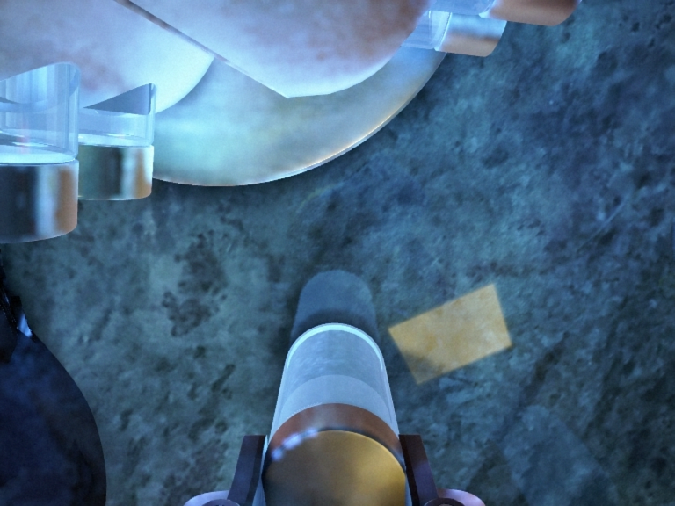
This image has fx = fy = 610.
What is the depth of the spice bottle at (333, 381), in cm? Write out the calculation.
Actual span: about 3.9 cm
Edges: (280, 384), (387, 380)
Span in pixels = sqrt((387 - 280)^2 + (384 - 380)^2) = 107 px
Depth = focal length * actual span / span in pixels = 610 * 3.9 / 107 = 22.2 cm
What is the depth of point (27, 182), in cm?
11.6
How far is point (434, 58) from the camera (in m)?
0.219
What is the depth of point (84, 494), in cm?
27.7
